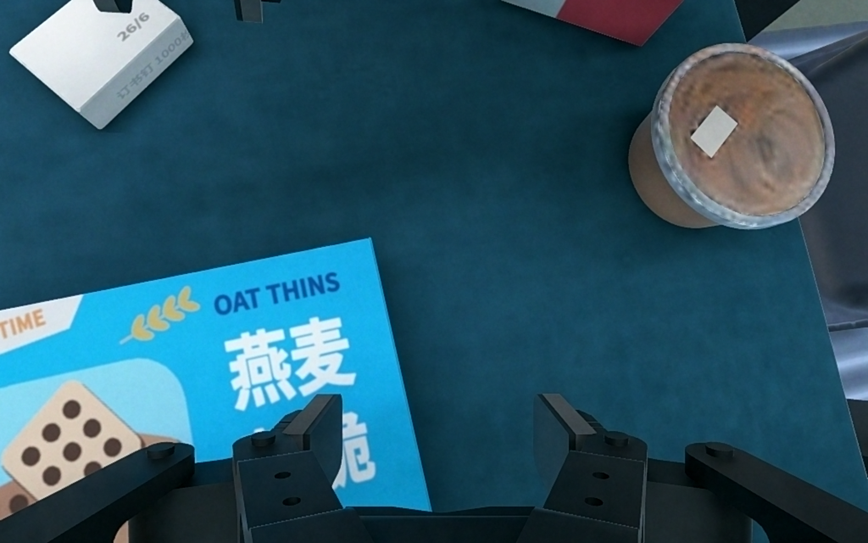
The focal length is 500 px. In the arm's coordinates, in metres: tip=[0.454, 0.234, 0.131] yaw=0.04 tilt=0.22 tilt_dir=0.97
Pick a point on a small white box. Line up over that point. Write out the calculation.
Small white box: at (115, 55)
Going straight down, the gripper lands at: (410, 398)
Offset right in the picture ≈ -0.134 m
Offset up in the picture ≈ 0.150 m
Picture right, in the arm's axes = (cos(yaw), sin(yaw)) = (cos(0.04), sin(0.04)) = (0.999, 0.040)
Picture up, in the arm's axes = (-sin(yaw), cos(yaw)) = (-0.040, 0.999)
Move = offset right * picture right + offset up * picture up = -0.134 * (0.999, 0.040) + 0.150 * (-0.040, 0.999) = (-0.140, 0.144) m
Goal = tip + move = (0.454, 0.234) + (-0.140, 0.144) = (0.314, 0.378) m
Length of the move = sqrt((-0.140)^2 + 0.144^2) = 0.201 m
Lined up before moving (within 0.02 m)? 0.201 >= 0.02, so no
